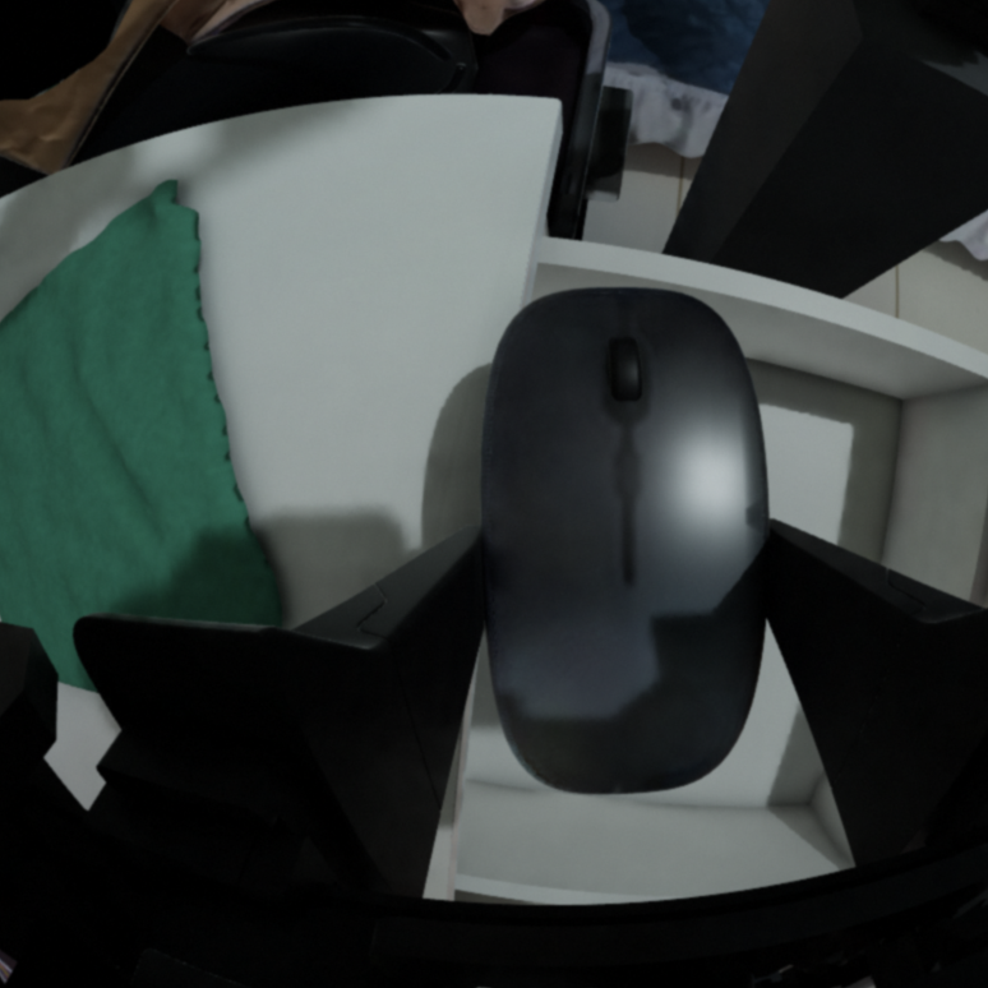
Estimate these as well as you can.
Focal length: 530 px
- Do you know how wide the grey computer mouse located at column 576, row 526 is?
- 5.5 centimetres
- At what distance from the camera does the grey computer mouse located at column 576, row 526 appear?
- 9.6 centimetres
